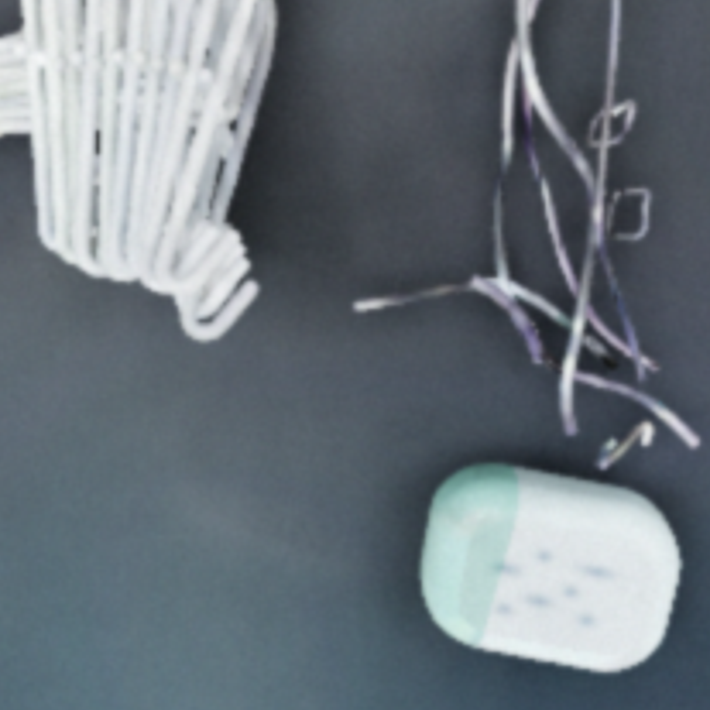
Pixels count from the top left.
Input: Checking: how far is the spot at pixel (135, 80) from the white earbud case near (488, 577)? A rough figure will do.
Output: In the real scene, the spot at pixel (135, 80) and the white earbud case near (488, 577) are separated by 14 centimetres, point to point.
Input: Checking: how far is the spot at pixel (550, 207) from the thin tangled strands near (505, 286)? A rough figure will do.
Output: In the real scene, the spot at pixel (550, 207) and the thin tangled strands near (505, 286) are separated by 2 centimetres, point to point.
Input: Checking: how far is the spot at pixel (214, 149) from the spot at pixel (632, 553)? A rough figure will do.
Output: In the real scene, the spot at pixel (214, 149) and the spot at pixel (632, 553) are separated by 14 centimetres, point to point.
Input: Checking: how far is the spot at pixel (197, 87) from the spot at pixel (529, 509)? A rough figure will do.
Output: In the real scene, the spot at pixel (197, 87) and the spot at pixel (529, 509) are separated by 13 centimetres, point to point.
Input: in the picture how much farther away the white earbud case near (488, 577) is than the spot at pixel (135, 80)
A rough figure will do.
Output: How much farther the white earbud case near (488, 577) is than the spot at pixel (135, 80) from the camera: 6 centimetres.
Input: If I'm looking through this camera, how far away is the thin tangled strands near (505, 286)? A rough figure will do.
Output: In this image, the depth of the thin tangled strands near (505, 286) is roughly 29 centimetres.
Input: What's the z-distance of the spot at pixel (529, 509) from the camera? A rough figure will do.
Output: The camera is separated from the spot at pixel (529, 509) by 30 centimetres.
Input: I need to know: is the spot at pixel (632, 553) nearer the camera than the spot at pixel (241, 70) is? (yes/no)
Output: no
